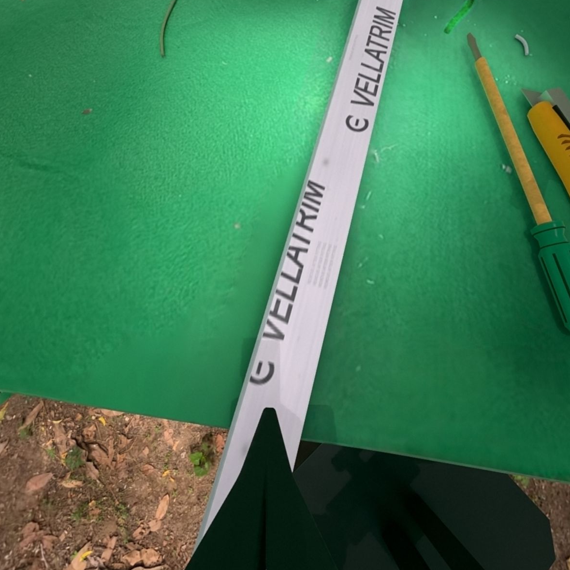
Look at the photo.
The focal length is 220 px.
* **point-to-point distance the spot at (308, 489)–the long white trim profile at (296, 286):** 0.750 m
* **the long white trim profile at (296, 286) camera range:** 0.143 m
* **lens-to-spot at (341, 116) distance:** 0.172 m
* **depth of the spot at (522, 162):** 0.195 m
* **the spot at (308, 489) depth:** 0.637 m
